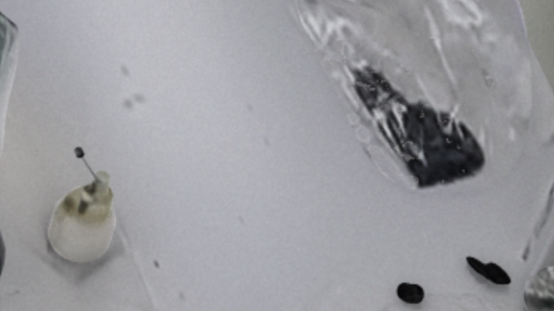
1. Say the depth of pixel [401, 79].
~232 cm
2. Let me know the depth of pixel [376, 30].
~234 cm
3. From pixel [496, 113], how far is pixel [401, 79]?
~7 cm
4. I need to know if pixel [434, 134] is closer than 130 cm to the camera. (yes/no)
no
